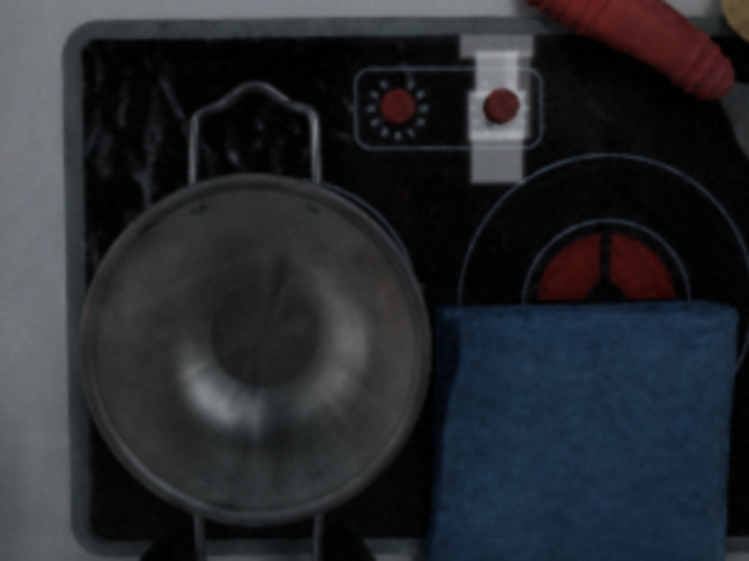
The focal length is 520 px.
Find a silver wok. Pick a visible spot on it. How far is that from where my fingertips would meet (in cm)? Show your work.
Where the fingertips would meet: pixel (263, 547), depth ≈ 16.3 cm
Silver wok: pixel (242, 345), depth ≈ 17.2 cm
Forward = object depth - fingertip depth = 17.2 - 16.3 = 0.9 cm
Right of the fingertips ≈ -0.8 cm
Down from the fingertips ≈ -6.2 cm
Straight-line distance = √(forward² + right² + down²) = √(0.9² + (-0.8)² + (-6.2)²) = 6.3 cm
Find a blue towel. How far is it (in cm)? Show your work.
Pixel: (594, 447)
Edge pixels: (434, 445), (729, 460)
Size in pixels = √((729 - 434)² + (460 - 445)²) = 295 px
Real size ≈ 10.3 cm
Distance = focal length × real size / size in pixels = 520 × 10.3 / 295 = 18.2 cm
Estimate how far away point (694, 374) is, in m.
0.180
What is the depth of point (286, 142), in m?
0.186
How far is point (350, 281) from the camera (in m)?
0.165
